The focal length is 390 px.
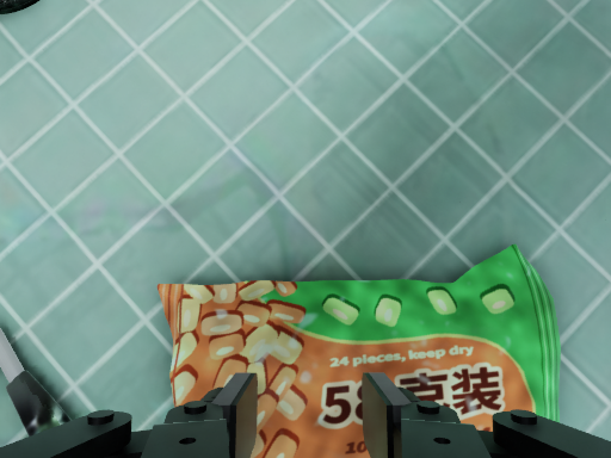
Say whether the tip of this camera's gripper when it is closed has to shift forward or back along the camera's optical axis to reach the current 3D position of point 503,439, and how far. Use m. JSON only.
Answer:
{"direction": "back", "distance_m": 0.045}

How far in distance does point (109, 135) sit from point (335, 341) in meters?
0.164

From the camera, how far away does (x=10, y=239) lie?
0.209 m

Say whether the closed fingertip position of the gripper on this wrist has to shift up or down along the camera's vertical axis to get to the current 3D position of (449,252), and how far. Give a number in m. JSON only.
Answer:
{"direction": "up", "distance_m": 0.045}

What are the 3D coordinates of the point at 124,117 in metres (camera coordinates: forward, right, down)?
(0.217, -0.100, -0.062)

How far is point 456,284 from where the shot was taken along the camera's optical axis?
7.61 inches

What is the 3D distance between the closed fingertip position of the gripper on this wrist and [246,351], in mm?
55

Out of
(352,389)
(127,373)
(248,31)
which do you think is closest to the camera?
(352,389)

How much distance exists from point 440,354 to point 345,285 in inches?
2.06

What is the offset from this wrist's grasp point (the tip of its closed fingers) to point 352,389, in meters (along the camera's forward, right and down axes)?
(0.044, 0.019, 0.012)

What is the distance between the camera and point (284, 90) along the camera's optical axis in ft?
0.715

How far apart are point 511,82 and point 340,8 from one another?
104mm

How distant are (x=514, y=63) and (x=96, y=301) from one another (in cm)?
26.1

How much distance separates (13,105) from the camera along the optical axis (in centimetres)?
21.8

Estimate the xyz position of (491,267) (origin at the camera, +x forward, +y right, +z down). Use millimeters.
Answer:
(194, 92, 19)

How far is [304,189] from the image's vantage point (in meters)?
0.211

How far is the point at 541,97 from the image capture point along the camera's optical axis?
217 millimetres

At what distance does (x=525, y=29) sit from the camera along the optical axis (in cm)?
22.2

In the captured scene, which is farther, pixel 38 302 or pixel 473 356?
pixel 38 302

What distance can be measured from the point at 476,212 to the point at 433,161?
3.6 centimetres

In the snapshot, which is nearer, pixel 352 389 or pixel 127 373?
pixel 352 389

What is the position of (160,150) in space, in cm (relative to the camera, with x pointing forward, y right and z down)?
(21.4, -7.9, -4.3)

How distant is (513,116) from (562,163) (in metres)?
0.037

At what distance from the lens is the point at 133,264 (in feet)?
0.678

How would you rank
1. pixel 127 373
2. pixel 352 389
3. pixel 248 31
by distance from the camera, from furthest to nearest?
pixel 248 31
pixel 127 373
pixel 352 389

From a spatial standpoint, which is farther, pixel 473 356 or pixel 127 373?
pixel 127 373

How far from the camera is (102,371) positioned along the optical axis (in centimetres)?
20.0
